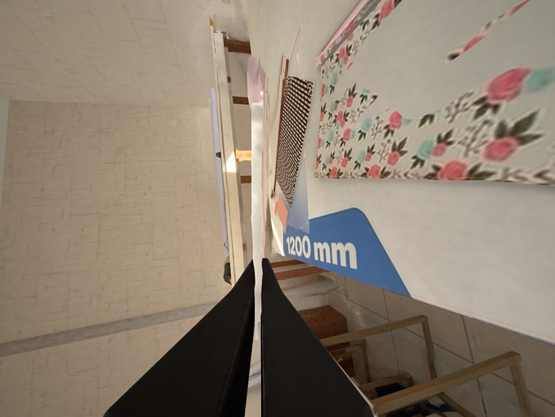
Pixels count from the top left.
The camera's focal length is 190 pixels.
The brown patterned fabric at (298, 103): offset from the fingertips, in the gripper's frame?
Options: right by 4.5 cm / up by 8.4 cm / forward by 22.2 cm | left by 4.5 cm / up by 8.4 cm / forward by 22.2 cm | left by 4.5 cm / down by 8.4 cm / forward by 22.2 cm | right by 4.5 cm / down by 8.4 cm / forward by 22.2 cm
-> right by 4.5 cm / up by 8.4 cm / forward by 22.2 cm
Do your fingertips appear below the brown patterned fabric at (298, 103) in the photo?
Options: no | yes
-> yes
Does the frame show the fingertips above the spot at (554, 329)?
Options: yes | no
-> yes
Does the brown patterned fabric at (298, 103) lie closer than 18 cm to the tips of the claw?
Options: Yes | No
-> No
